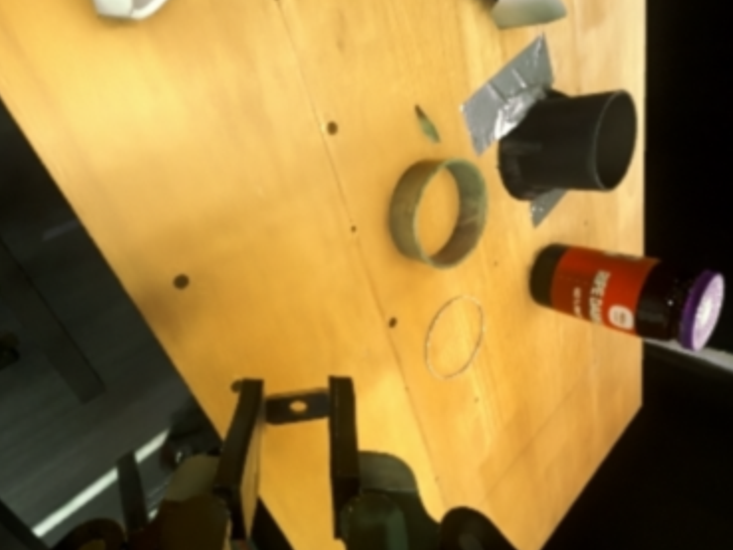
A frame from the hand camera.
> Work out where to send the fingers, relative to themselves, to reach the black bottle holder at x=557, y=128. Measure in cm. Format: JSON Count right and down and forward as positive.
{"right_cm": 20.0, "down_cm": -5.5, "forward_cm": 23.2}
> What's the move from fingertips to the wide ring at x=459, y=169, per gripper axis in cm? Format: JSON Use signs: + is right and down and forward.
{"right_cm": 11.8, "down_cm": -2.7, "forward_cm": 20.8}
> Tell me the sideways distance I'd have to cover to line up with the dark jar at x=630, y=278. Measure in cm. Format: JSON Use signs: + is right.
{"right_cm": 27.7}
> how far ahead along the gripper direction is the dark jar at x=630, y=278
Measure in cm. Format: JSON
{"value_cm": 20.4}
